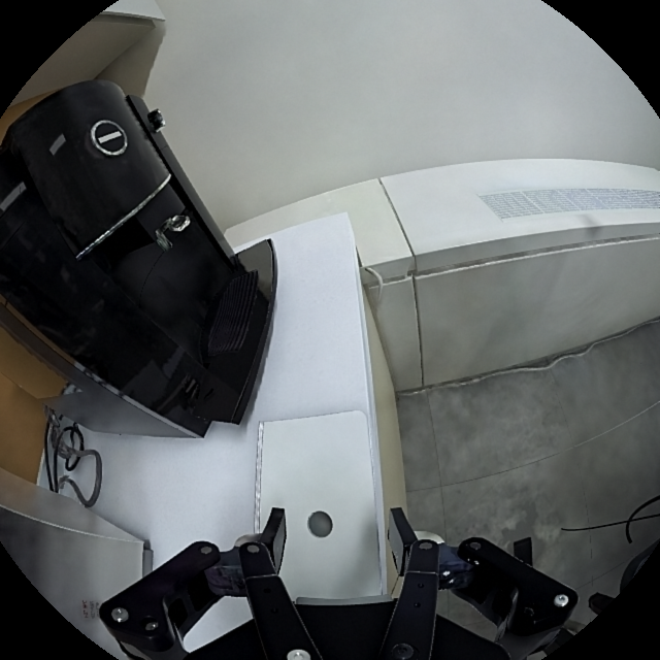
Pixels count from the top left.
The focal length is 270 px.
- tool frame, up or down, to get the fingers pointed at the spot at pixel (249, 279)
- Move up.
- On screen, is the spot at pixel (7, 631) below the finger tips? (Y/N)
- Y.
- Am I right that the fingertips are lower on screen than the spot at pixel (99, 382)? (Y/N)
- Y.
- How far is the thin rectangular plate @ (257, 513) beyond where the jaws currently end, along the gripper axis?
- Estimated 5.4 centimetres.
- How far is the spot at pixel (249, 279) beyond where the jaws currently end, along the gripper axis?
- Estimated 18.0 centimetres.
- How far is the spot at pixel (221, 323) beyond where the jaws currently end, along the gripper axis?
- Estimated 15.6 centimetres.
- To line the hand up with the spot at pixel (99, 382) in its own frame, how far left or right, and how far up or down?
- You'd move 18.7 centimetres left and 6.7 centimetres up.
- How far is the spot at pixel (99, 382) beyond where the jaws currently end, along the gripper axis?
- Estimated 2.3 centimetres.
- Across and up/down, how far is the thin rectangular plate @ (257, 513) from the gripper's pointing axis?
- It's 6.2 centimetres left and 3.2 centimetres down.
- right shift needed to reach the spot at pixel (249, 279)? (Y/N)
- N
